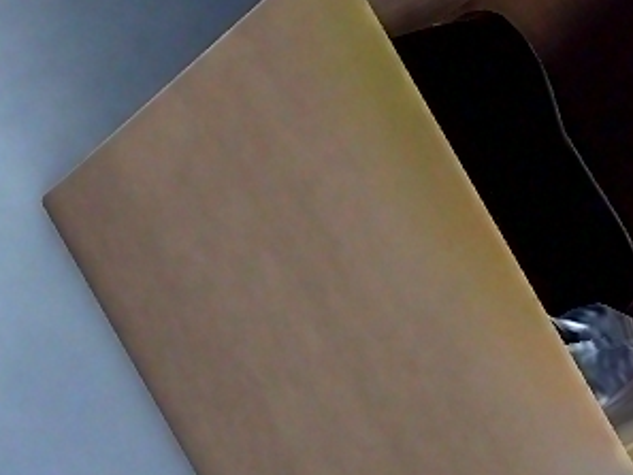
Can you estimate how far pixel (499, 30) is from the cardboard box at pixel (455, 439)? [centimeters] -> roughly 41.0 cm
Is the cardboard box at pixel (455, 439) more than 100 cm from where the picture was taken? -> No
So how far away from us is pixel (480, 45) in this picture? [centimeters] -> Depth: 109.0 cm.
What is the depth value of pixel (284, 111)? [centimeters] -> Approximately 80.3 cm.
